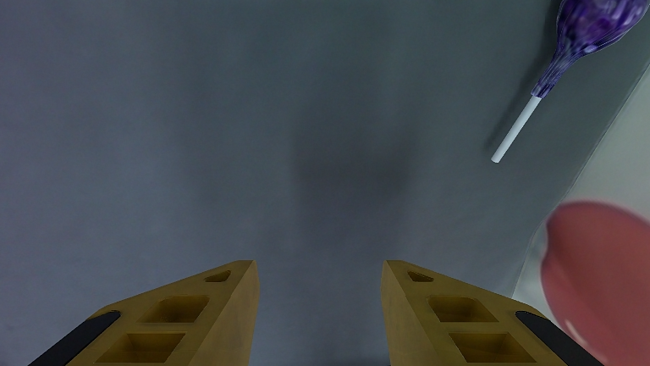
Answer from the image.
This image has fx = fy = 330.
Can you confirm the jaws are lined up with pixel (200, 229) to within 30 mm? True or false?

false

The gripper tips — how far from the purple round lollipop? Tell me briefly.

From the fingertips, the distance to the purple round lollipop comes to 124 mm.

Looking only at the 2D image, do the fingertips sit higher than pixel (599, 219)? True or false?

False.

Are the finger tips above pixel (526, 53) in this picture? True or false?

False.

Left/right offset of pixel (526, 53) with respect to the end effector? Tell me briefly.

The lateral shift required before the jaws line up with pixel (526, 53) is 85 mm right.

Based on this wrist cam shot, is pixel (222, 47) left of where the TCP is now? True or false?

true

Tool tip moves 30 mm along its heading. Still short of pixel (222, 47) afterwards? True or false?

true

